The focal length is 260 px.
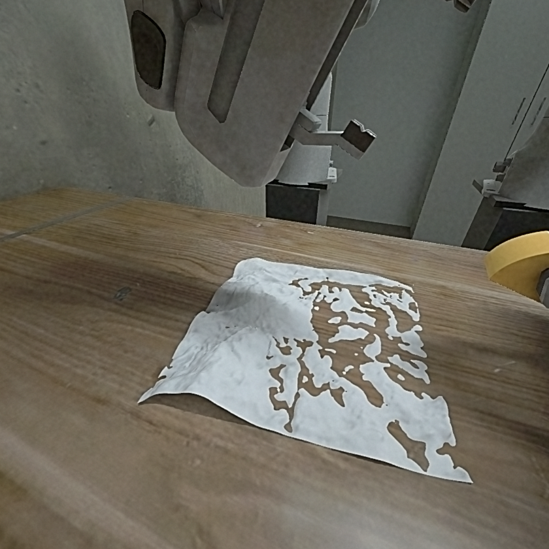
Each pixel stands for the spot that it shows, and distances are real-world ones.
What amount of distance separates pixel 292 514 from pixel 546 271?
0.18 m

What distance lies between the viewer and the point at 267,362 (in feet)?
0.61

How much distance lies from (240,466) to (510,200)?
65.3cm

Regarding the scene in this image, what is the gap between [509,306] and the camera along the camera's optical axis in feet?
0.81

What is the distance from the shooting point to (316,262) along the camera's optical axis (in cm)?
31.9

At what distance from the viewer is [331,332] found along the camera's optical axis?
0.21 m

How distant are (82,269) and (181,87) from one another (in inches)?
9.53

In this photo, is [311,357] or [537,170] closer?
[311,357]

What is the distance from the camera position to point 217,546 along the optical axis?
0.339ft

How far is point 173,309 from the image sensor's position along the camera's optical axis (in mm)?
238

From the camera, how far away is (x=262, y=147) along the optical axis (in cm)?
17.1

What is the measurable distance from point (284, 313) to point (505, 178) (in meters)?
0.58

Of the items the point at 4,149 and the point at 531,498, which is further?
the point at 4,149

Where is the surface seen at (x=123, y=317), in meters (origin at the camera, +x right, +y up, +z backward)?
(-0.137, -0.042, -0.228)

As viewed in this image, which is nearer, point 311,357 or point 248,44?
point 248,44

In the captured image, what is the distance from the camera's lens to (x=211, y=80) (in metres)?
0.17

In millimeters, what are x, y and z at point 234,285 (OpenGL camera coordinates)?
(-42, -15, -259)
